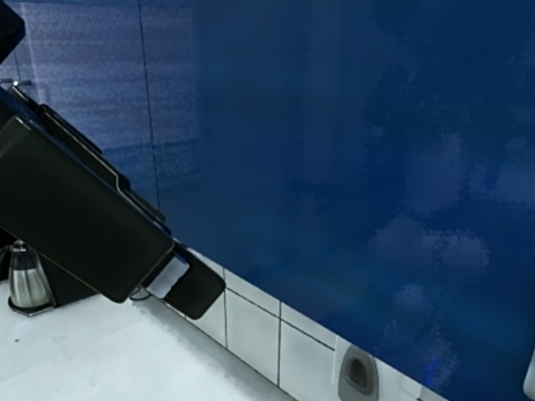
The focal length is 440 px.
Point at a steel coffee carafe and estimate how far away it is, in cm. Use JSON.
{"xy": [27, 273], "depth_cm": 136.4}
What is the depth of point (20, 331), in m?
1.311
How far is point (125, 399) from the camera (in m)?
1.051
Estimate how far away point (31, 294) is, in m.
1.381
